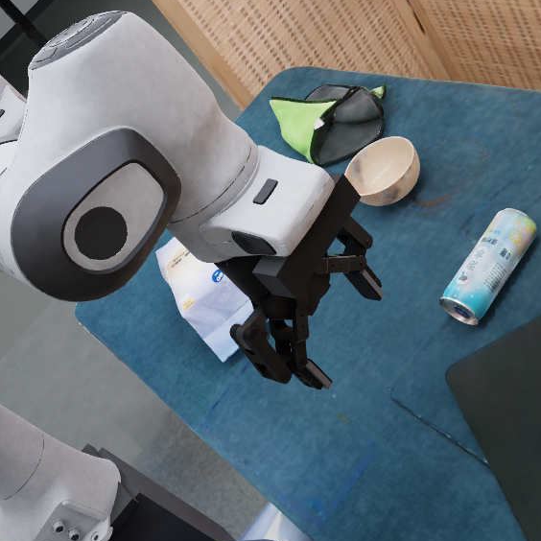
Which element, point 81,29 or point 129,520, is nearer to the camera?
point 81,29

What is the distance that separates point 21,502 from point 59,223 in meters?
0.708

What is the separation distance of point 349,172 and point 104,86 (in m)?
0.776

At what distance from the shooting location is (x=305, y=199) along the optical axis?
0.491 metres

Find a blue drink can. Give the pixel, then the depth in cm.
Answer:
[501,246], 93.0 cm

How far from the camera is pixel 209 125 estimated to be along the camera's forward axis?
1.615 feet

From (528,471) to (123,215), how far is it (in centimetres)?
54.5

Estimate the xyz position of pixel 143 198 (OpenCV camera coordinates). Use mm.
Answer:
(-77, -44, 459)

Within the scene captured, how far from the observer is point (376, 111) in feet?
4.259

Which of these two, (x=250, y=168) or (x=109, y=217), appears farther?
(x=250, y=168)

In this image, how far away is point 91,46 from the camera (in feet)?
1.451

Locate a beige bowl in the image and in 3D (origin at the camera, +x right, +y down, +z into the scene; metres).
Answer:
(387, 173), at (0.185, -0.154, 1.205)

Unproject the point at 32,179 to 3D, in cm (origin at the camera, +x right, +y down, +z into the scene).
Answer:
(-13.8, -5.3, 44.2)

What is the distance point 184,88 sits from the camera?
0.477 m

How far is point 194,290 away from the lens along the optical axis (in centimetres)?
113.9

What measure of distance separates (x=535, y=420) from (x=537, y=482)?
7.0 centimetres

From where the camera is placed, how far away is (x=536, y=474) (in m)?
0.781

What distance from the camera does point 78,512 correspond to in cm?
105.2

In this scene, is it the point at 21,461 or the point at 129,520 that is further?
the point at 129,520
